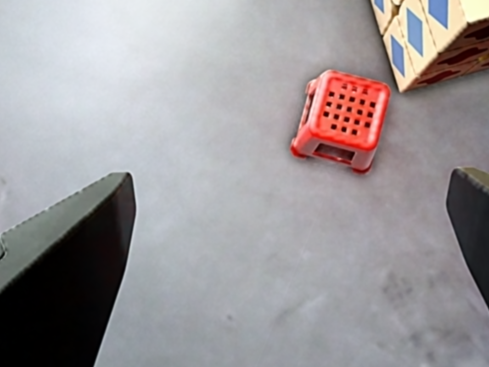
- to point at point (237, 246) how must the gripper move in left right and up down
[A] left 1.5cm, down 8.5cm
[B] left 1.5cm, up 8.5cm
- A
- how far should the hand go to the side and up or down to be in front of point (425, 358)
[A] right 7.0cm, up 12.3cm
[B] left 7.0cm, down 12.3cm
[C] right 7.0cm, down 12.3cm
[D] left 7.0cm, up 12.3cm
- C
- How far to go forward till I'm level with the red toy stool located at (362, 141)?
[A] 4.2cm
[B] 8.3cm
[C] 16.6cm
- B
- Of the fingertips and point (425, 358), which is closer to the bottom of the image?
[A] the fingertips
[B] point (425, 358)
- B
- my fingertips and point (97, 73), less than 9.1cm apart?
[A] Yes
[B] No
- B
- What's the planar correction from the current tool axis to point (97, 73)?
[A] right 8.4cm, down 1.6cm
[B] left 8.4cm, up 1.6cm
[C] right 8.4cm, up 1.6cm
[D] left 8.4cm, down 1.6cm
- D
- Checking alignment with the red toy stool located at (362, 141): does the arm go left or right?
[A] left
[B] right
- B
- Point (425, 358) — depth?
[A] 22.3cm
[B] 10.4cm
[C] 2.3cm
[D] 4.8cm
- A
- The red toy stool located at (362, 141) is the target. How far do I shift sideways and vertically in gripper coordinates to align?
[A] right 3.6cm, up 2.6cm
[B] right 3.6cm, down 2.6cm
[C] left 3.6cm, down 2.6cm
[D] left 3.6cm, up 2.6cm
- B
